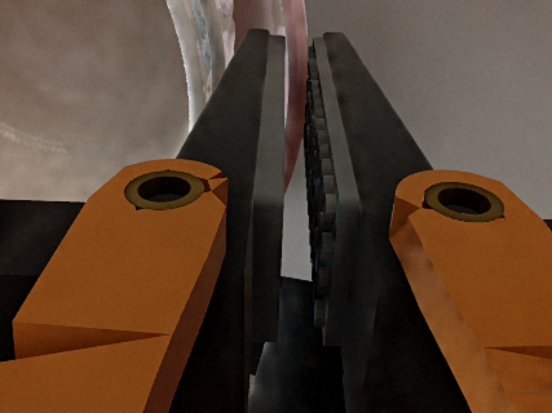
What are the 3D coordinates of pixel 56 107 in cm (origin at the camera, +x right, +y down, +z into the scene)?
(-6.9, -3.1, 16.9)

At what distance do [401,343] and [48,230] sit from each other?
3.0cm

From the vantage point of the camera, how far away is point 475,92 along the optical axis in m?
0.247

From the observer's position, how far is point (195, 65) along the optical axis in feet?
0.313

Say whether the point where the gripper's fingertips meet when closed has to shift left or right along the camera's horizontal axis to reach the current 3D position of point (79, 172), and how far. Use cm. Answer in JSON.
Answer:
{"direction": "left", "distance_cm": 6.5}

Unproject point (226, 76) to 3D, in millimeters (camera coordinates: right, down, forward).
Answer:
(-7, -19, 79)

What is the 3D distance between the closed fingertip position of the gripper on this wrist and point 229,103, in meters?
0.041

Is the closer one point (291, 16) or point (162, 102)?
point (291, 16)

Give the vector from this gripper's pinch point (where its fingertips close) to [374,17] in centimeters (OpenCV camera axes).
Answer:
(4.0, -6.1, 13.1)

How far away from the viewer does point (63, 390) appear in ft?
0.082

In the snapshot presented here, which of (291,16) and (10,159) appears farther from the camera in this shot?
(10,159)

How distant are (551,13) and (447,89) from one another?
0.051 metres

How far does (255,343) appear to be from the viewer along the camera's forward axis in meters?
0.863

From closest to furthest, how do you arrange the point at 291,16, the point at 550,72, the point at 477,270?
the point at 477,270
the point at 291,16
the point at 550,72

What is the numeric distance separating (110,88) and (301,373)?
40.2 cm

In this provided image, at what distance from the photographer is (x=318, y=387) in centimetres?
48.9

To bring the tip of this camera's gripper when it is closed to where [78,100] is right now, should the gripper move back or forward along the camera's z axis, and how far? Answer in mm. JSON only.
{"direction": "forward", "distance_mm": 59}

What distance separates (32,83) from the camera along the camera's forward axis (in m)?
0.167

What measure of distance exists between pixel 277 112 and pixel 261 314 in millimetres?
26

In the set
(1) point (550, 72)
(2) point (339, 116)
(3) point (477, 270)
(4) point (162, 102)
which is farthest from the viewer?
(1) point (550, 72)

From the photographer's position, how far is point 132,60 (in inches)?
6.18

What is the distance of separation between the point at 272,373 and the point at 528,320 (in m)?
0.523

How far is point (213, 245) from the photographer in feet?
0.118

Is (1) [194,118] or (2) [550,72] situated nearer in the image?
(1) [194,118]

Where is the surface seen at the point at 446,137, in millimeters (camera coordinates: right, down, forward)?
(84, -34, 261)

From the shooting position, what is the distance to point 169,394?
0.094ft
